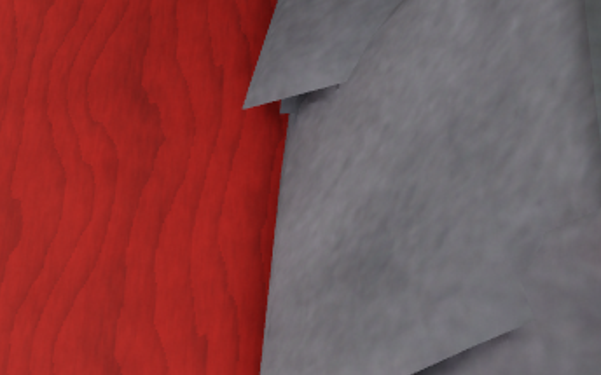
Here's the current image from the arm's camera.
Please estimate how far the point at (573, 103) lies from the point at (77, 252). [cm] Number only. 11.7
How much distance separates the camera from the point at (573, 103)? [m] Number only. 0.152
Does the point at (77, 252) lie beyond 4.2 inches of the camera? Yes
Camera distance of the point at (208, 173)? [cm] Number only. 23.5
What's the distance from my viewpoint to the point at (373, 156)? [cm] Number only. 19.6
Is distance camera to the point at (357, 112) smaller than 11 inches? Yes
